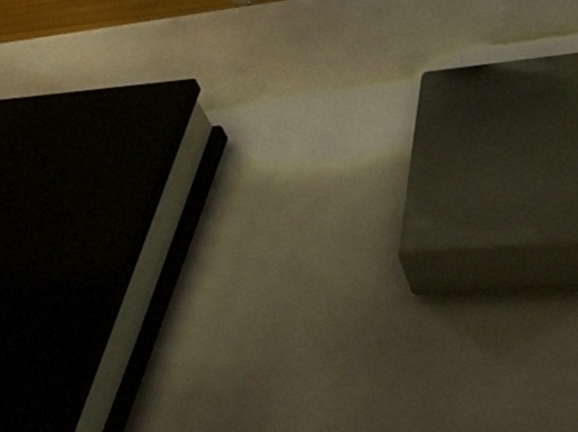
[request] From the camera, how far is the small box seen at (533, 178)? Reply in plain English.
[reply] In camera coordinates, the small box seen at (533, 178) has a depth of 0.203 meters.
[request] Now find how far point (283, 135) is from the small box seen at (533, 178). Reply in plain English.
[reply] The distance of the small box seen at (533, 178) from point (283, 135) is about 0.096 meters.
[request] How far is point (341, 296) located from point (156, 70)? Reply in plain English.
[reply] Measured in 3D, the distance from point (341, 296) to point (156, 70) is 0.141 meters.
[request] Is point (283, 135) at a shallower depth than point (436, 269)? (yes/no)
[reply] no
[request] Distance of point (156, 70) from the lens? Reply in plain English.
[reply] The distance from the camera to point (156, 70) is 0.323 meters.
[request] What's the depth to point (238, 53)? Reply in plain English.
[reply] From the lens, point (238, 53) is about 0.313 meters away.
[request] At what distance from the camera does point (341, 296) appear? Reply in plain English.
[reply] Looking through the camera, point (341, 296) is about 0.223 meters away.
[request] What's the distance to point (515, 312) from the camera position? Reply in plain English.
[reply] In camera coordinates, point (515, 312) has a depth of 0.202 meters.
